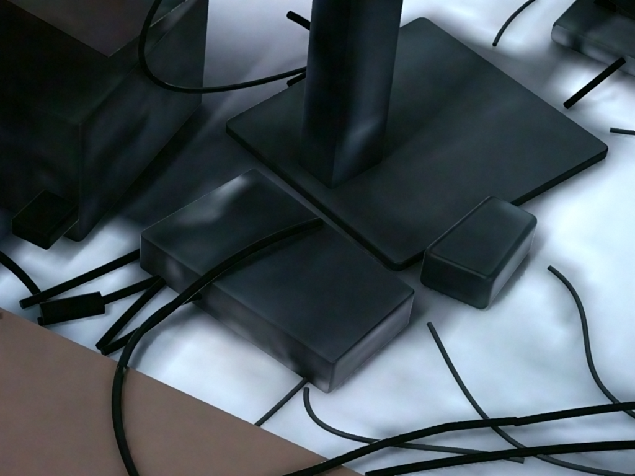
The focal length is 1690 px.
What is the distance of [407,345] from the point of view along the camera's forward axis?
902mm

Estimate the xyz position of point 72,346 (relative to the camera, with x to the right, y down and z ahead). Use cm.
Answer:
(-12.6, 5.6, 87.4)

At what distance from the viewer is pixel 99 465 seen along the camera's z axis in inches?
32.32

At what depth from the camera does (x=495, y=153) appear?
3.305ft

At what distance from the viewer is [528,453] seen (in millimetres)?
851

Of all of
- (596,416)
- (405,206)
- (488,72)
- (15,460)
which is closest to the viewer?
(15,460)

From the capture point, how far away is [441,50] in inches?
42.31

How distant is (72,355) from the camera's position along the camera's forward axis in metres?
0.87

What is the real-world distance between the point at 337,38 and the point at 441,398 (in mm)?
199

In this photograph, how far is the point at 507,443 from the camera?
33.83 inches

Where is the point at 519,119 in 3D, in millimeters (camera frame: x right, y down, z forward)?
(123, -72, 1031)

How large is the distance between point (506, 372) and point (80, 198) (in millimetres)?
247

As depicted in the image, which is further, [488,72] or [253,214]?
[488,72]

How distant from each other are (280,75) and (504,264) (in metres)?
0.20

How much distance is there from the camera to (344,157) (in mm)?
963

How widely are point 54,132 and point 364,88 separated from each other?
0.567 ft

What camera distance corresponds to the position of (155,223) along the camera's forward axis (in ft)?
3.13

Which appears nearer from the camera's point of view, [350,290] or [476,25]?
[350,290]

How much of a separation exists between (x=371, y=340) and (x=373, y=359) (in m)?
0.02

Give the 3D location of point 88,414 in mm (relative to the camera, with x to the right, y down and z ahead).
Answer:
(-114, 88, 843)

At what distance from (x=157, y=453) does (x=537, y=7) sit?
45.5 cm

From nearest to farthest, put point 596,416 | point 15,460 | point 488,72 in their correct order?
point 15,460 → point 596,416 → point 488,72

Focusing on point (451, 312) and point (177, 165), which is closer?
point (451, 312)
